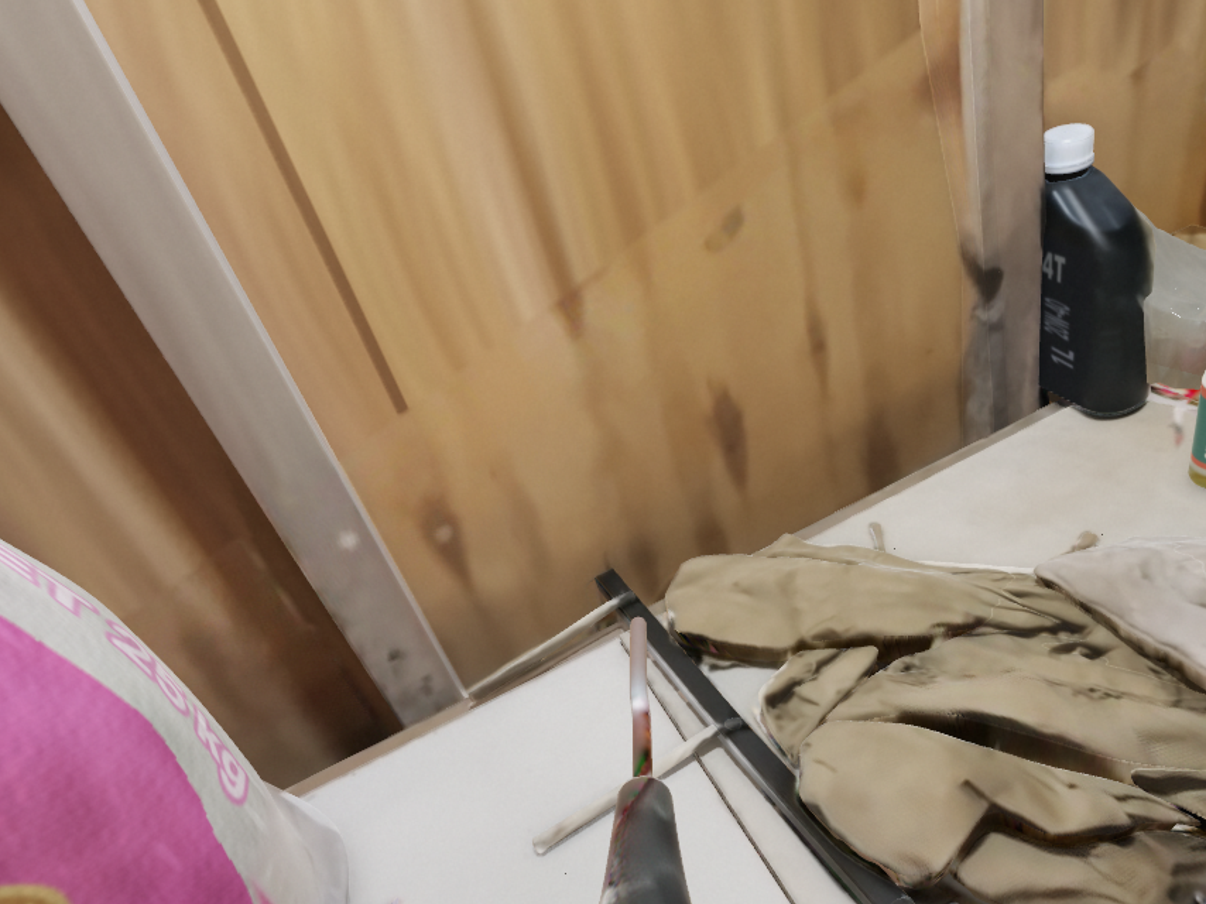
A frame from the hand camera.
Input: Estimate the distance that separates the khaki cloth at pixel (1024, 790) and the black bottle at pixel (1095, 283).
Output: Approx. 45.7 cm
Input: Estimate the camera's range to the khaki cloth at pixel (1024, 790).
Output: Approx. 48.5 cm
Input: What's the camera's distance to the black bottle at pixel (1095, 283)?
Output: Approx. 73.5 cm
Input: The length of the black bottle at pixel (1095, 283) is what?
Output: Approx. 20.0 cm
